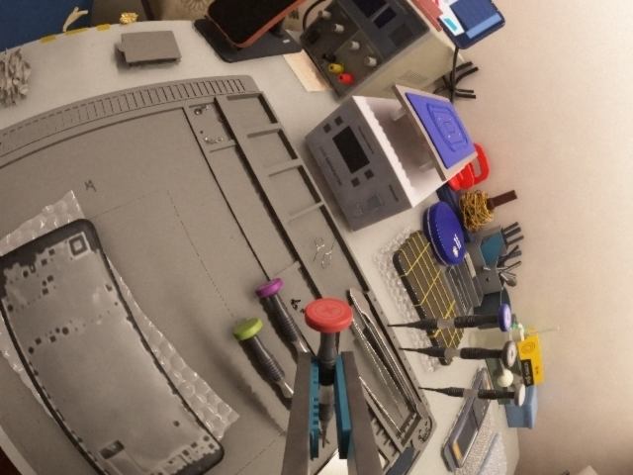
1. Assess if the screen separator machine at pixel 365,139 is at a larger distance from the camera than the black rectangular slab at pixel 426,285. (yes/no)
No
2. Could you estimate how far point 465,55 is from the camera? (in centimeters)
32.4 cm
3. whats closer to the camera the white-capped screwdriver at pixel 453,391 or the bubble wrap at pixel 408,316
The white-capped screwdriver
